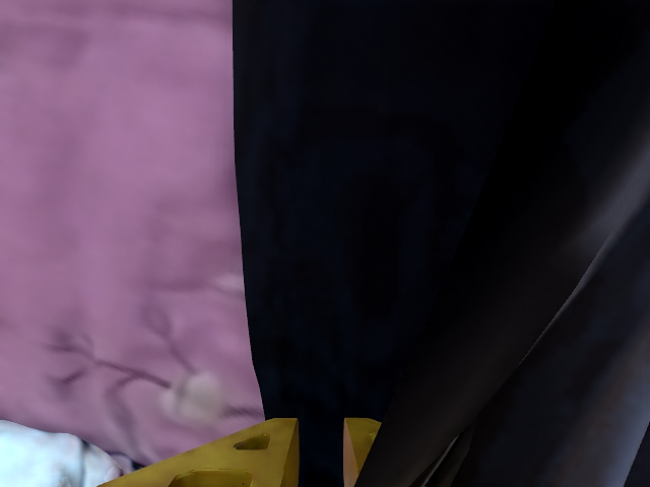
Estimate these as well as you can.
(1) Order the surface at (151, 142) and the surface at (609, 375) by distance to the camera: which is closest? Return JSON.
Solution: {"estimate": "surface at (609, 375)"}
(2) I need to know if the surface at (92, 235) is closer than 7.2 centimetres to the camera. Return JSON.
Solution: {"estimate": false}
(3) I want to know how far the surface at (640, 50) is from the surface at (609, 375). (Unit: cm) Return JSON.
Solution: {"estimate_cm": 4.0}
